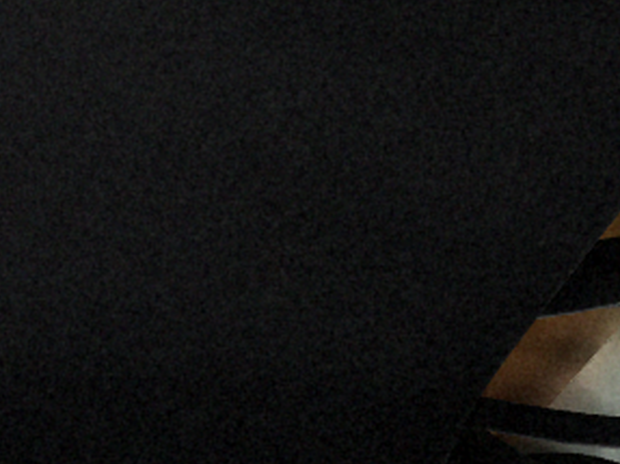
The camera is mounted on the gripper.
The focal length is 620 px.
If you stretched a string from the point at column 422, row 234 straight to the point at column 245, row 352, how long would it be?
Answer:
2.3 centimeters
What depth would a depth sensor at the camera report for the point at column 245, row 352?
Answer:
7.0 centimeters
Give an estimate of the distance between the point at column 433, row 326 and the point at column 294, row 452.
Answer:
2.2 centimeters
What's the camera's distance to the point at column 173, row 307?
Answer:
6.5 centimeters
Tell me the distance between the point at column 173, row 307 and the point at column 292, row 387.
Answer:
1.7 centimeters
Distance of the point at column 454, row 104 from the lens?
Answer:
6.1 centimeters
